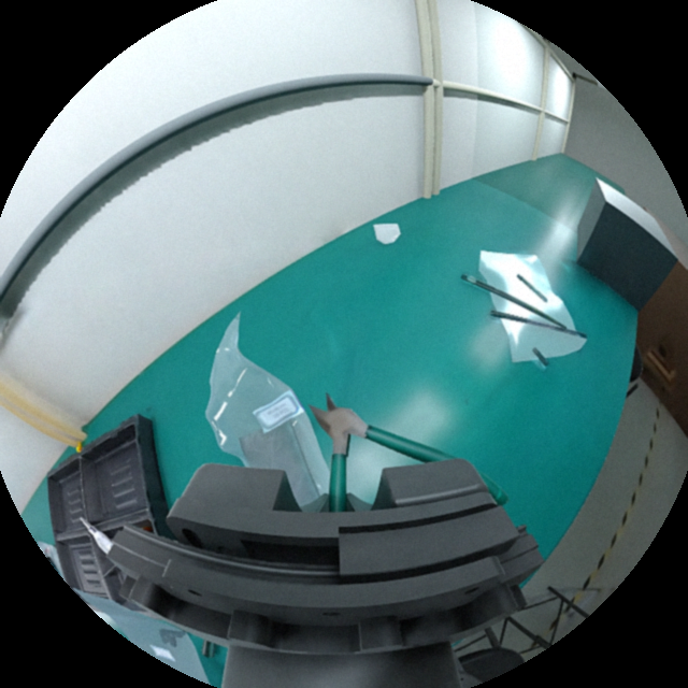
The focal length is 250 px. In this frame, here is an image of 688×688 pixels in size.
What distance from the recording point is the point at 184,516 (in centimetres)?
2.9

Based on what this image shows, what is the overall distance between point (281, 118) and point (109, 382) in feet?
1.99

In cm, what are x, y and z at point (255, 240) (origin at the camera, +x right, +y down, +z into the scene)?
(-16.9, -19.8, 43.5)

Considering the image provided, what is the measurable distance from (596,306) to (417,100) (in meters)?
0.64

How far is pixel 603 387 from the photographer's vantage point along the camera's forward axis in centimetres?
27.5

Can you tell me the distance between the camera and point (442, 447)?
291 mm

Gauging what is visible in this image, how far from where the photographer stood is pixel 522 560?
0.94 inches

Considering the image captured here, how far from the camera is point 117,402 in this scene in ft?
1.28

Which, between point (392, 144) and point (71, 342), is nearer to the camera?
point (71, 342)

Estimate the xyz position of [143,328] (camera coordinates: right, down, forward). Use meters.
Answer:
(-0.382, -0.030, 0.375)

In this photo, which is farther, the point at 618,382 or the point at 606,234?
the point at 606,234

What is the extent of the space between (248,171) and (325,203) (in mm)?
186

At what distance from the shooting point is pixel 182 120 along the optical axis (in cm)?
19.4

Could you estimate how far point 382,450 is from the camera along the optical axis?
0.30 metres

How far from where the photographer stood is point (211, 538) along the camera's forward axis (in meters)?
0.03

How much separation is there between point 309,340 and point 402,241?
31.4 cm

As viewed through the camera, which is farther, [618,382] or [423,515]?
[618,382]
